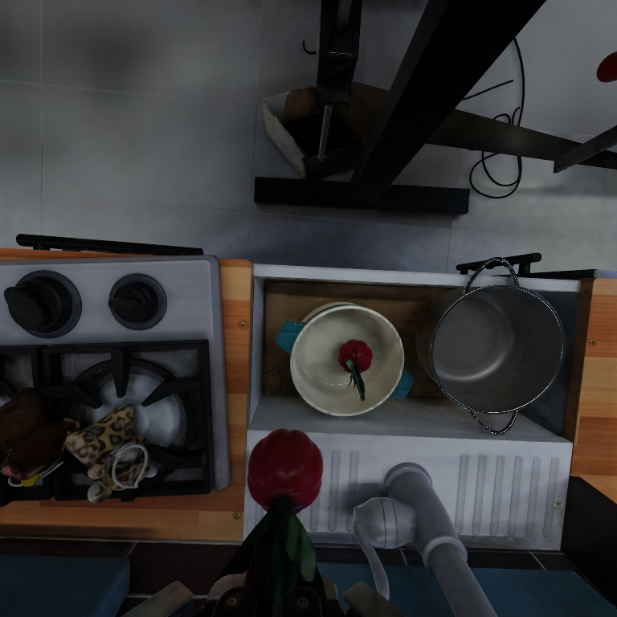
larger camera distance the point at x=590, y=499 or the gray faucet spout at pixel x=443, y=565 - The point at x=590, y=499.
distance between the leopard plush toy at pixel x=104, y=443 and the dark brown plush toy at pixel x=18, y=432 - 58 mm.
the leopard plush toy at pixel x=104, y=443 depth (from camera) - 214 mm.
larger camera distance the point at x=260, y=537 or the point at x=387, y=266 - The point at x=387, y=266.
